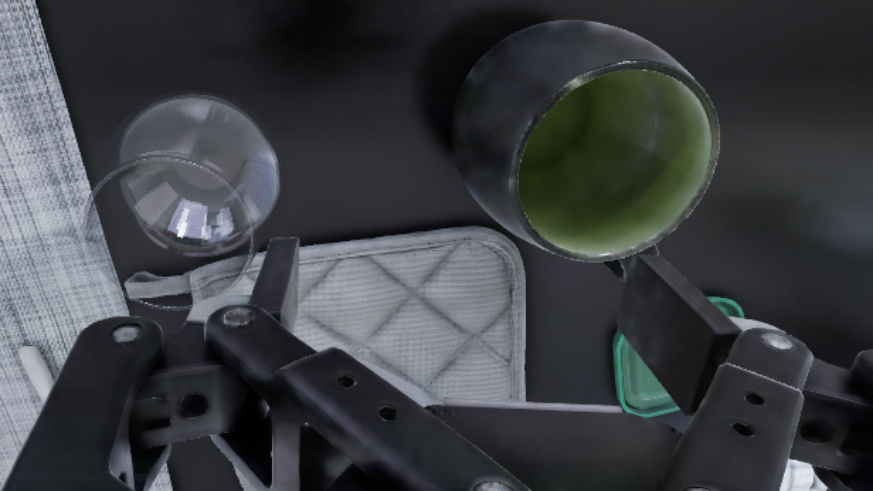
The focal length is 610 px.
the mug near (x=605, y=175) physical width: 11.5 centimeters
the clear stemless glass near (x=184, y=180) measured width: 7.5 centimeters
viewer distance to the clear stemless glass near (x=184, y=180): 34.6 centimeters
